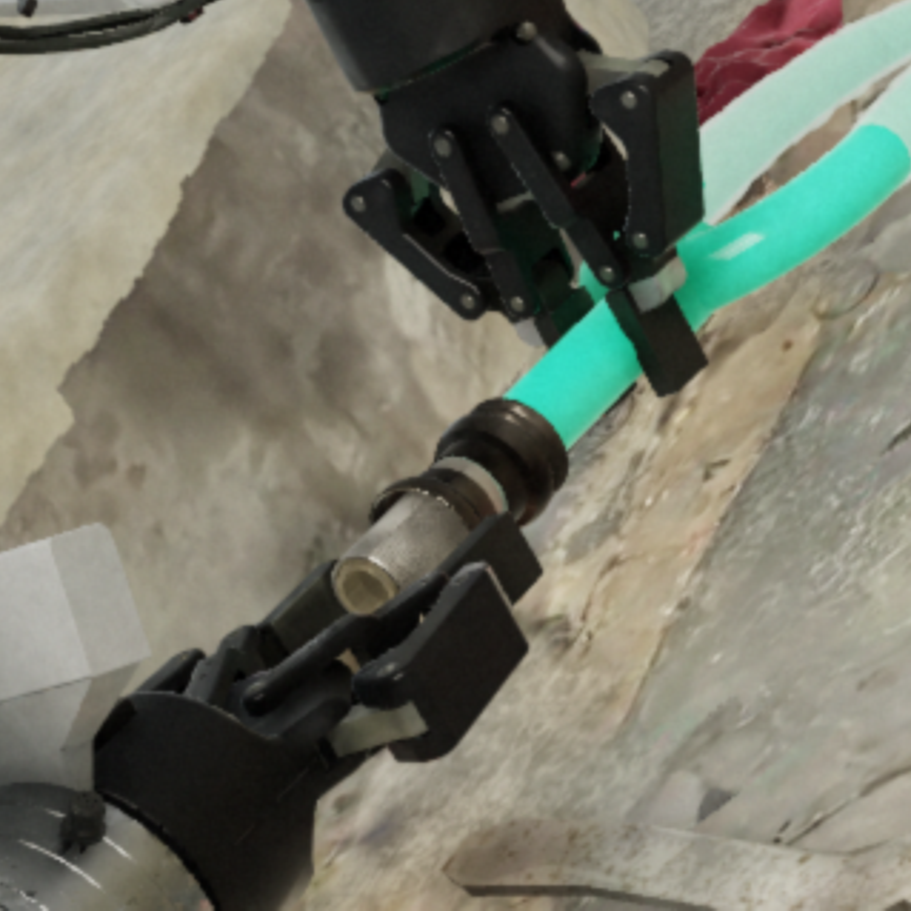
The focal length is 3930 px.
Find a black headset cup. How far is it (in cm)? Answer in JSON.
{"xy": [466, 435], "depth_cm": 117.3}
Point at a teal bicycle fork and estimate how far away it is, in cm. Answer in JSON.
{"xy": [769, 115], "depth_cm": 139.9}
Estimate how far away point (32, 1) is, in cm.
133.2
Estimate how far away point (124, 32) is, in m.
1.340
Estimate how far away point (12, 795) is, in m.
0.997
